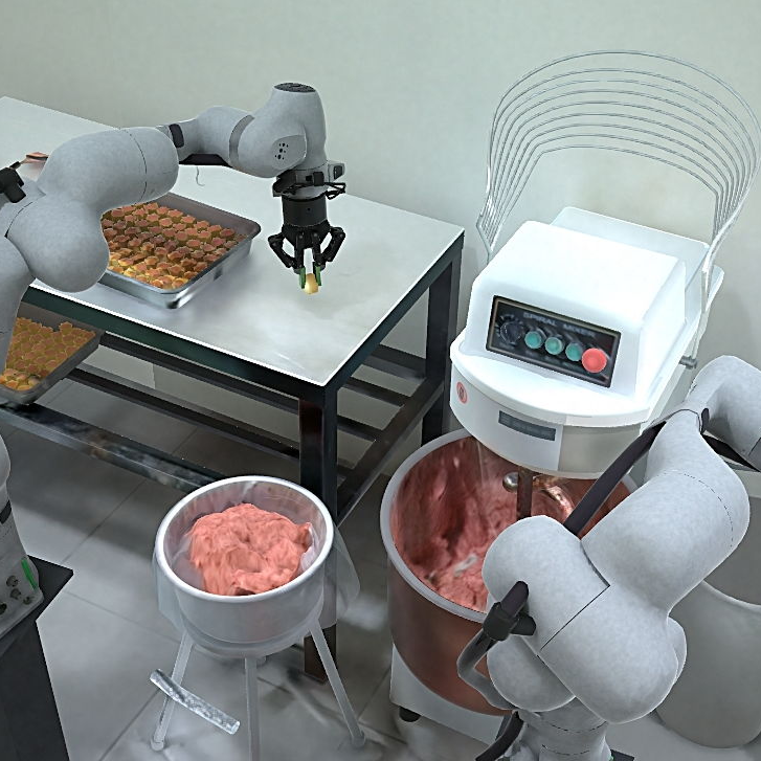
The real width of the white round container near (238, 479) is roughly 1.0ft.
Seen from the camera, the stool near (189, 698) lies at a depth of 7.0ft.
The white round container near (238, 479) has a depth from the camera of 7.0ft.
